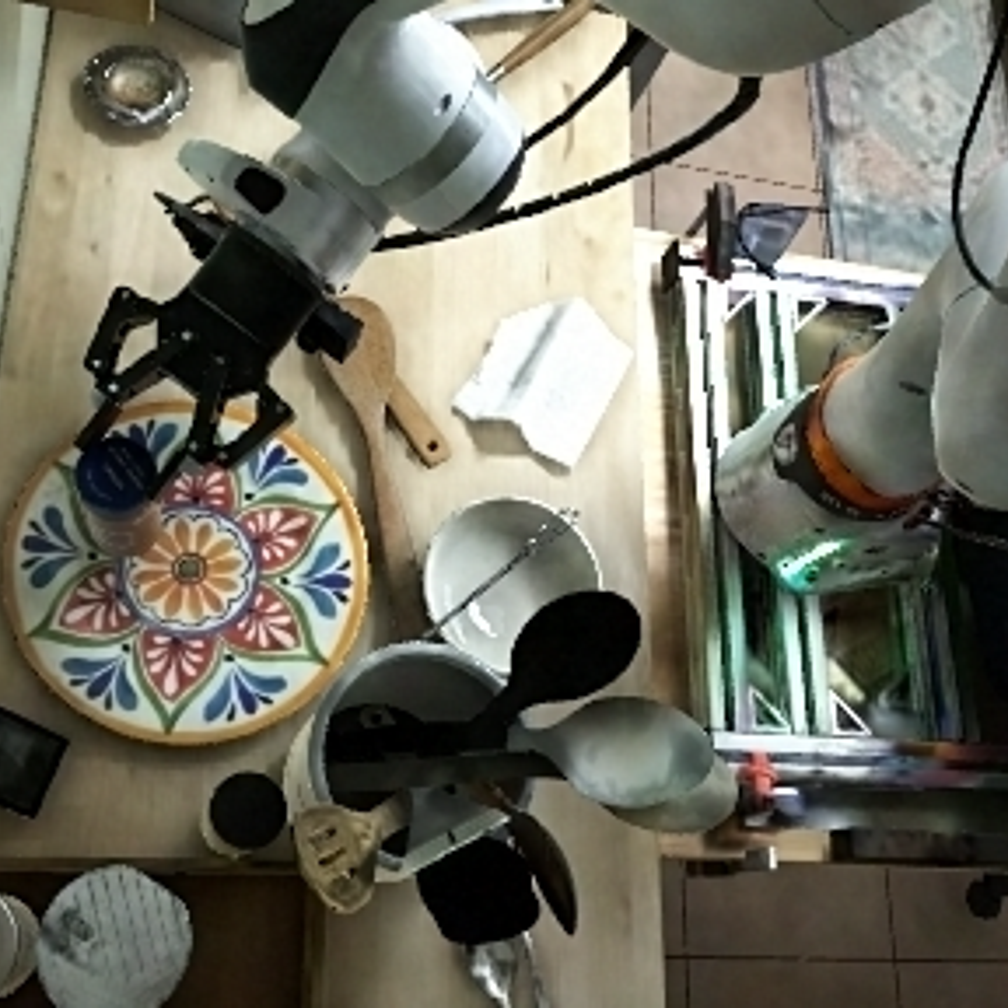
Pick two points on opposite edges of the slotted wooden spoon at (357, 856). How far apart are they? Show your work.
True size ≈ 5.5 cm
Edges: (350, 812), (366, 902)
Size in pixels = √((366 - 350)² + (902 - 812)²) = 91 px
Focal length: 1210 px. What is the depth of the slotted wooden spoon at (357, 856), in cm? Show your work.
Distance from the camera = focal length × true size / size in pixels = 1210 × 5.5 / 91 = 73.1 cm
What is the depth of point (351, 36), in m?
0.63
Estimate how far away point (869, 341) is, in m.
1.24
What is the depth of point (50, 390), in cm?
93.7
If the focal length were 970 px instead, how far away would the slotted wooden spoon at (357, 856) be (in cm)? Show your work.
Distance from the camera = focal length × true size / size in pixels = 970 × 5.5 / 91 = 58.6 cm
